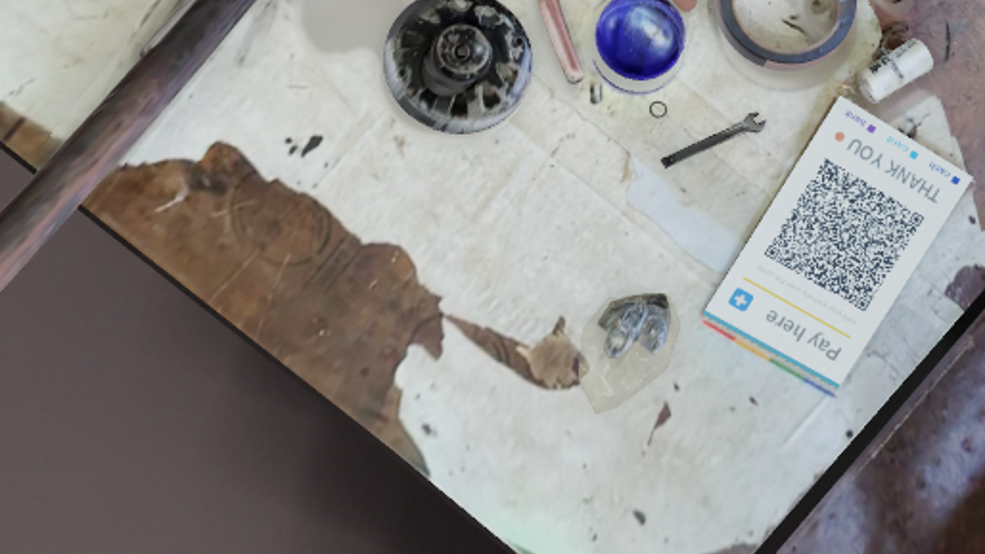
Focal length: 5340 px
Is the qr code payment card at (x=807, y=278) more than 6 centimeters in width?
Yes.

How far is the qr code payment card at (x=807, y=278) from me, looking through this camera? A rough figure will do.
439 centimeters.

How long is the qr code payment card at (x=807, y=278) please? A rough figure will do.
22 centimeters.

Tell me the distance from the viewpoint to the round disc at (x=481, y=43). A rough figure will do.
438 centimeters.

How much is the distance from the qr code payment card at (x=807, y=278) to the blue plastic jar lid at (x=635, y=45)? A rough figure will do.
24 centimeters.

